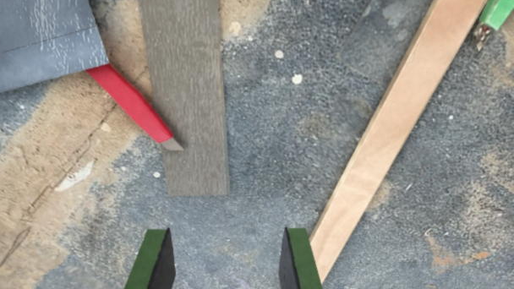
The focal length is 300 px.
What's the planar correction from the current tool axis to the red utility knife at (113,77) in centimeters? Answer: left 10.7 centimetres / up 3.4 centimetres
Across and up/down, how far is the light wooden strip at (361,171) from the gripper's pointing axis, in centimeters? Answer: right 12.4 centimetres / down 6.2 centimetres
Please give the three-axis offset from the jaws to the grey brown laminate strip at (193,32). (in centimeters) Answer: left 3.6 centimetres / up 7.1 centimetres / forward 17.3 centimetres
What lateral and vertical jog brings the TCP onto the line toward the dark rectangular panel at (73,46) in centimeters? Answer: left 12.9 centimetres / up 6.1 centimetres
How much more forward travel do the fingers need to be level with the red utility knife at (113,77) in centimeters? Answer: about 16.5 centimetres
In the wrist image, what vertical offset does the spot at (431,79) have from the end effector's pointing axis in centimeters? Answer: up 3.2 centimetres
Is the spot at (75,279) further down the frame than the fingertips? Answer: yes
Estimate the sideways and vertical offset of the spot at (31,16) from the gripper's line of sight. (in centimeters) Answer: left 16.0 centimetres / up 8.4 centimetres
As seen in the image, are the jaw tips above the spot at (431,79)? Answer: no
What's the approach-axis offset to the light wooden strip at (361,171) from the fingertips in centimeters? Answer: about 16.7 centimetres
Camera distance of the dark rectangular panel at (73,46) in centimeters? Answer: about 24.2 centimetres
